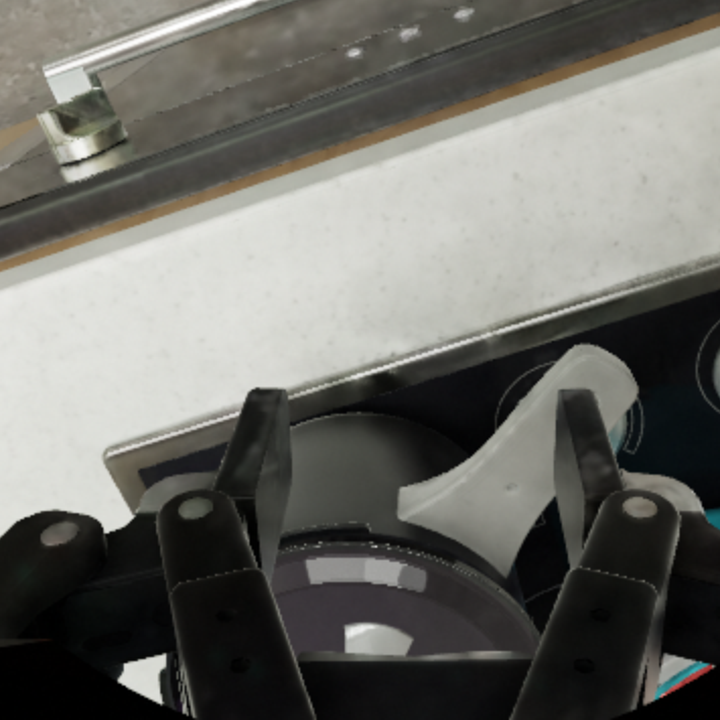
Query: If I want the fingers aimed exactly at the spot at pixel [207, 447], how do I shift them without going forward? Use a full sentence.
Result: The gripper is lined up with the spot at pixel [207, 447] once it moves 3.1 inches to the left and 3.7 inches down.
Query: Depth of the spot at pixel [207, 447] from the viewer? Use a full sentence.
Result: From where the picture was taken, the spot at pixel [207, 447] is about 14.3 inches away.
